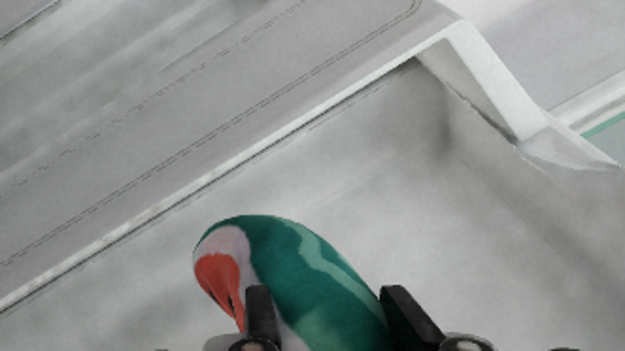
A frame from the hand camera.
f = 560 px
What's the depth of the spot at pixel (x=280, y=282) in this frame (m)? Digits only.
0.164
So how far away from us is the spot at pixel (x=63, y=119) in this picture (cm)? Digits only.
60.2
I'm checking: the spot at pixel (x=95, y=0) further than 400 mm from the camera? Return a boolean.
true
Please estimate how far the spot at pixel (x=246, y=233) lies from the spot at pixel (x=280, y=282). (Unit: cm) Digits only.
3.2
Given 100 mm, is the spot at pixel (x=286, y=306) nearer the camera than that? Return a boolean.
false
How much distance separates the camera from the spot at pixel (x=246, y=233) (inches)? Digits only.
7.5
